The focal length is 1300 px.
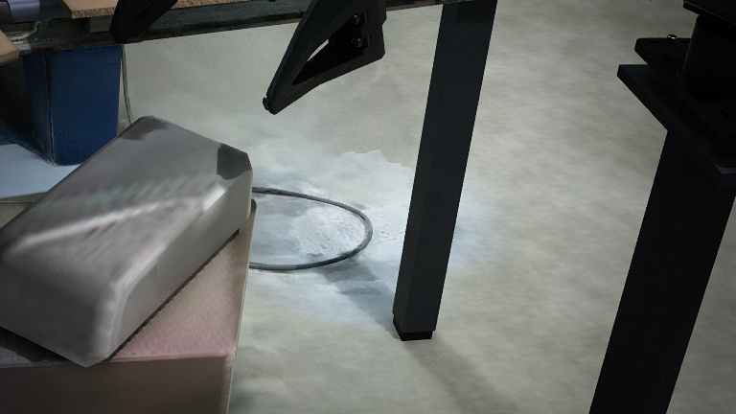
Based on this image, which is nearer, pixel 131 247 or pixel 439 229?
pixel 131 247

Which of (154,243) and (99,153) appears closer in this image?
(154,243)

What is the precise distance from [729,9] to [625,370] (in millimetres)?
416

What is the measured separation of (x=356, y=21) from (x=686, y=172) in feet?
2.079

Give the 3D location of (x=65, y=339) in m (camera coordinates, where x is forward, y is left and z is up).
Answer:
(0.607, 0.141, -0.062)

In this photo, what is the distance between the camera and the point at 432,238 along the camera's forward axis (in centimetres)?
196.1

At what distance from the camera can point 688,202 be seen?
4.017 ft

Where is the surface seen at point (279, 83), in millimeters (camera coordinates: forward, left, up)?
(648, 44, 61)

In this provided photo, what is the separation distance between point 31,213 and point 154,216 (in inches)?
2.31

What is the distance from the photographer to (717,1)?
1.104 metres

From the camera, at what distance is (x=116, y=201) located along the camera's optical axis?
2.105 ft

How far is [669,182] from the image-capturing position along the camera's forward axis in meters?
1.244

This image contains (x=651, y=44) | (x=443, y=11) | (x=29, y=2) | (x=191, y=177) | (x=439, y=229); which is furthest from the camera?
(x=439, y=229)

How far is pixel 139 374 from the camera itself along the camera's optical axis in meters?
0.636

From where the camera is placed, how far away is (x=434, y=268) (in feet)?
6.544

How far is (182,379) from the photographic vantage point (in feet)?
2.116

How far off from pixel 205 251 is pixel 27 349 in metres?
0.106
